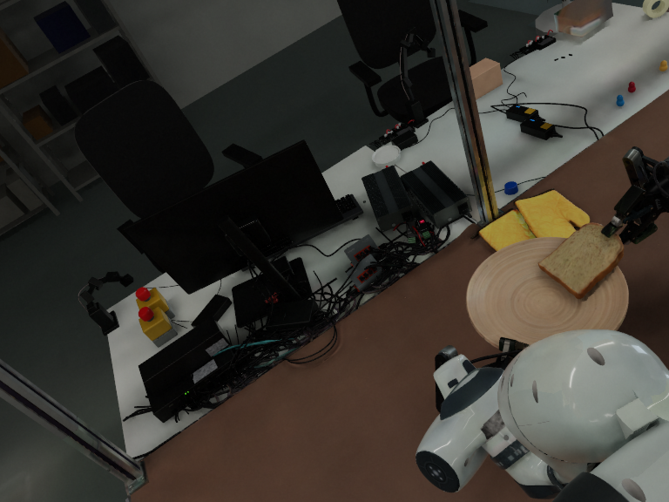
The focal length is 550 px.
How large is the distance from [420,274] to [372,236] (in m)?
0.260

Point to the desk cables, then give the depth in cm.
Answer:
(263, 342), 151.3 cm

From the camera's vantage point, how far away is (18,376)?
111.4 cm

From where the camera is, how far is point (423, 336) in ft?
4.451

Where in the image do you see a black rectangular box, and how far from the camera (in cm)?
(183, 360), 147.2 cm

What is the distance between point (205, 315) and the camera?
5.539ft

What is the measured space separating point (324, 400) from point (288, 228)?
506 mm

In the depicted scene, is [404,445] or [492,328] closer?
[492,328]

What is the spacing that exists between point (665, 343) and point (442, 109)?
4.116 ft

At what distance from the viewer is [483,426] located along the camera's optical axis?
2.258 ft

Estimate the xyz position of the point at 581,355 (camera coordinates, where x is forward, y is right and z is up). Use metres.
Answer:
(0.394, 0.182, -0.077)

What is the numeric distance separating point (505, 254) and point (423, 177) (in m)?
0.635

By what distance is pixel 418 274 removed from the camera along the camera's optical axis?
1.510 meters

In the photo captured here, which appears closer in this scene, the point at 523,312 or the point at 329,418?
the point at 523,312

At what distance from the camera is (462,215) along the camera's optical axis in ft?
5.278

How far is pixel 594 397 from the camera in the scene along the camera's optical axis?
378mm

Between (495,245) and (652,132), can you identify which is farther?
(652,132)

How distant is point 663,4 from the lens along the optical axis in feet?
6.515

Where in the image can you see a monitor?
[285, 179]

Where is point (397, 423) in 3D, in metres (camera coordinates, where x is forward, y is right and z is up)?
(1.218, 0.142, -0.386)
